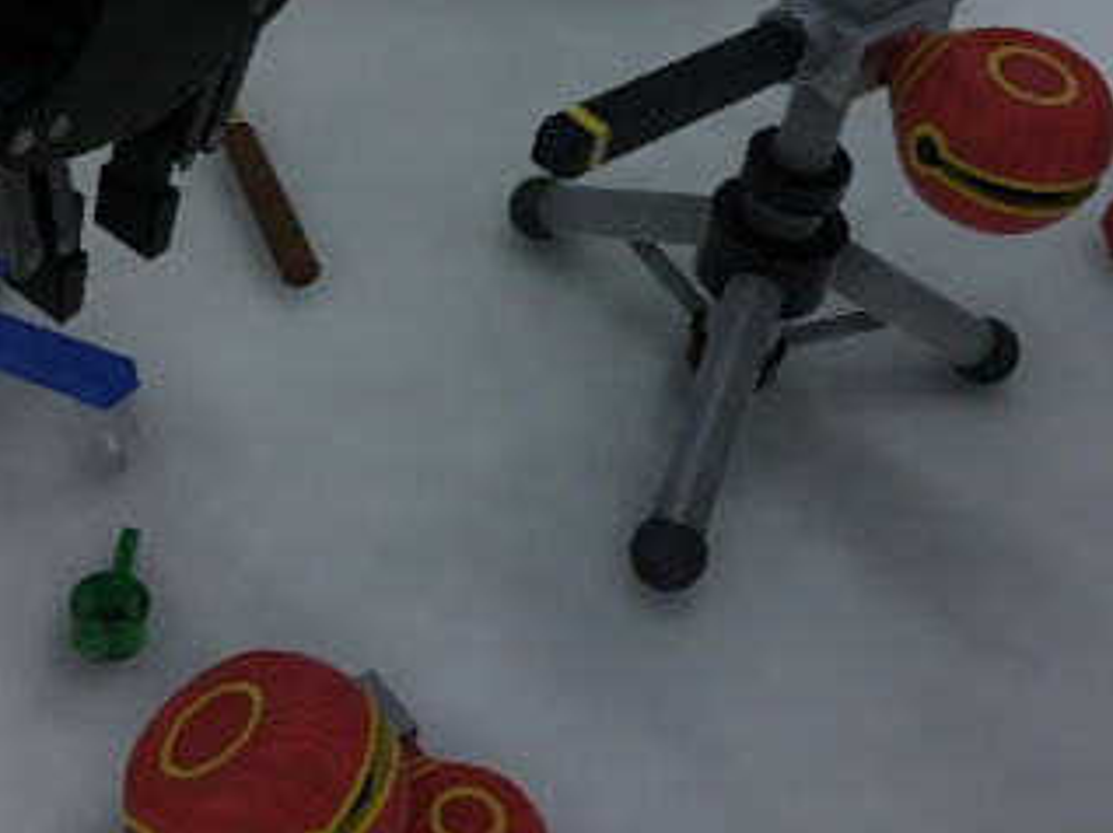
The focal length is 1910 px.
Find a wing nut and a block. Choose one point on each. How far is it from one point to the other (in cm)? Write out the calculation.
Wing nut: pixel (124, 645), depth ≈ 42.3 cm
Block: pixel (995, 117), depth ≈ 39.6 cm
Gap in the image plane ≈ 21.7 cm
Depth gap = 42.3 - 39.6 = 2.7 cm
Distance = √(gap in the image plane² + depth gap²) = √(21.7² + 2.7²) = 21.9 cm
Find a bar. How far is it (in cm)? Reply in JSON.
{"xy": [656, 106], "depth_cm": 39.5}
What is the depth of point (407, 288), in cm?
53.3
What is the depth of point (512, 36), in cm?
63.4
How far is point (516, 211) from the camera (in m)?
0.55
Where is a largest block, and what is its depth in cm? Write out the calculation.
Location: (208, 803)
Edge pixels: (122, 784), (406, 784)
Span in the image = 406 - 122 = 284 px
True span ≈ 5.5 cm
Distance = focal length × true span / span in the image = 1910 × 5.5 / 284 = 37.0 cm
